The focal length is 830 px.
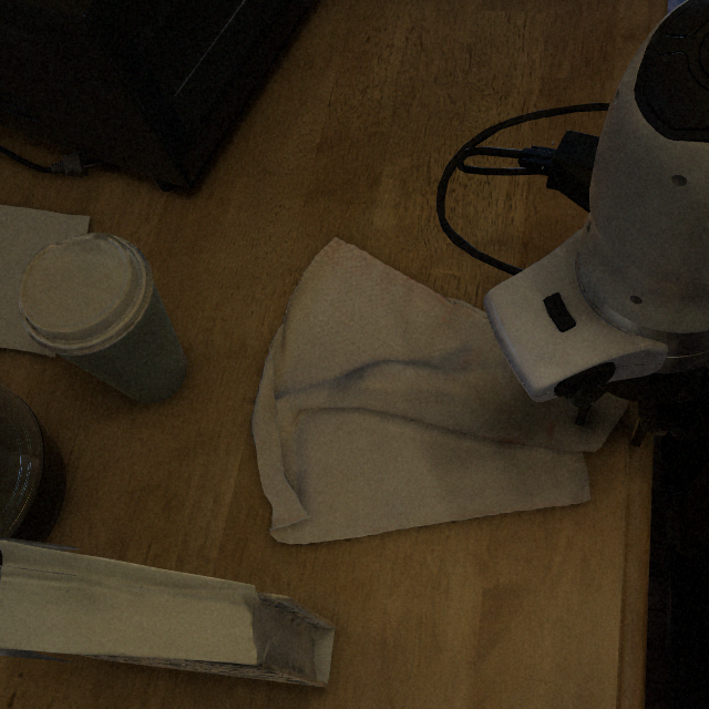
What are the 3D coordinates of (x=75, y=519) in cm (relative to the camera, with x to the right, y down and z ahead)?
(-21.2, 12.5, 63.5)

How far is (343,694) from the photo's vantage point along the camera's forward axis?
0.56 metres

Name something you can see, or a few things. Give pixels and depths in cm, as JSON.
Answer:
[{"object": "napkin holder", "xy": [120, 610], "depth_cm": 42.3}, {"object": "white towel", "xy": [341, 400], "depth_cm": 64.1}, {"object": "power cord", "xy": [80, 161], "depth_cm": 77.2}, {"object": "green cup", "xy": [158, 360], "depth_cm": 61.2}]

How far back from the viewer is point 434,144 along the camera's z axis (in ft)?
2.44

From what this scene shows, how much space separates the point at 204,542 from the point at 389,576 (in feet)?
0.46

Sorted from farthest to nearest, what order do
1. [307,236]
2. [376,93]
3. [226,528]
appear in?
[376,93], [307,236], [226,528]

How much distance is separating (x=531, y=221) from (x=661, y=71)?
1.320 ft

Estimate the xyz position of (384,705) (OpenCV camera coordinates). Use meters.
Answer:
(0.020, 0.231, 0.548)

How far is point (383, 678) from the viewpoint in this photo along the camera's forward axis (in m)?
0.56

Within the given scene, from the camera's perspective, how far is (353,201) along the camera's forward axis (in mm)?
730

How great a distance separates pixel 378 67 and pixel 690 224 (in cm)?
54.3

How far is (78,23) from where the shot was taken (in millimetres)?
584

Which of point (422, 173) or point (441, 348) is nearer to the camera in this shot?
point (441, 348)

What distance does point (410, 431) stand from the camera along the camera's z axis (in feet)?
2.05

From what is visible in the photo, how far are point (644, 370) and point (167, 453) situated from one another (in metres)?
0.38

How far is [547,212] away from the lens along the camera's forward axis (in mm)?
698

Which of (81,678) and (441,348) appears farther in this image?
(441,348)

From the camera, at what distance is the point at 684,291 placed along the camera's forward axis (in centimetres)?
35.6
